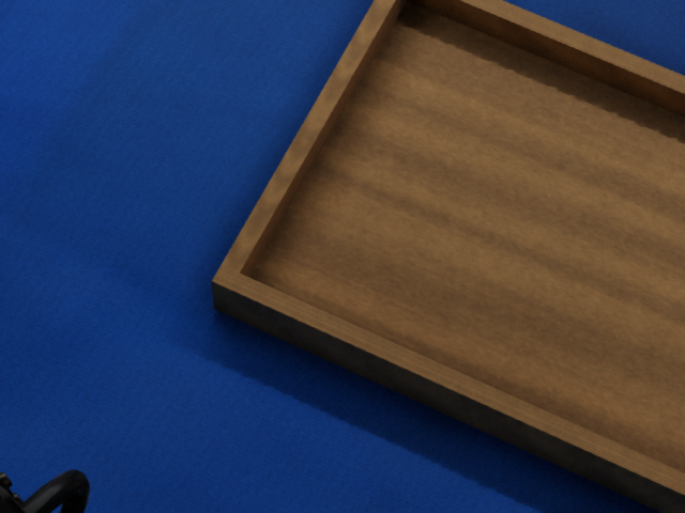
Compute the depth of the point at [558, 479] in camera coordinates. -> 86.3 cm
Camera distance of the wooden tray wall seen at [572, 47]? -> 92.2 cm
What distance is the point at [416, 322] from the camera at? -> 88.3 cm
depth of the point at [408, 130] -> 92.2 cm
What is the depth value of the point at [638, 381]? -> 87.3 cm
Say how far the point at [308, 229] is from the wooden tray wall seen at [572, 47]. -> 13.4 cm
